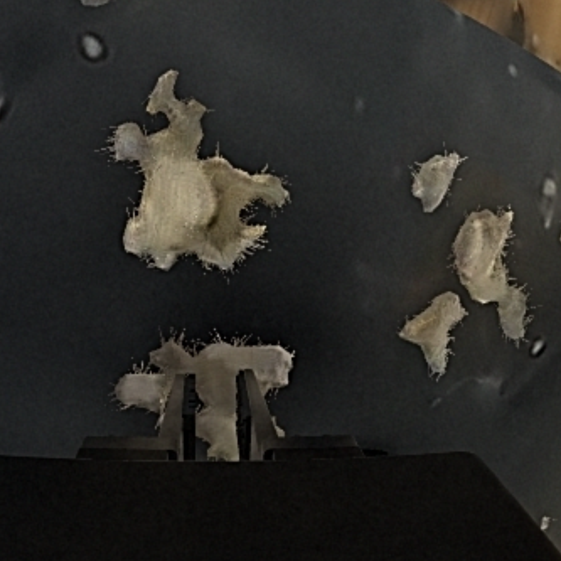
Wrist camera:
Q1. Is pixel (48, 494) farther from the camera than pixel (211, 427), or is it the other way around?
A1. pixel (211, 427)

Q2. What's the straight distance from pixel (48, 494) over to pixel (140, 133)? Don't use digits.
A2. one hundred twenty-eight millimetres

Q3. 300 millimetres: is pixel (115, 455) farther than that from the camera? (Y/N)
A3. N

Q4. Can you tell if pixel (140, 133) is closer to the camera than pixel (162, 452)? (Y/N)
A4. N

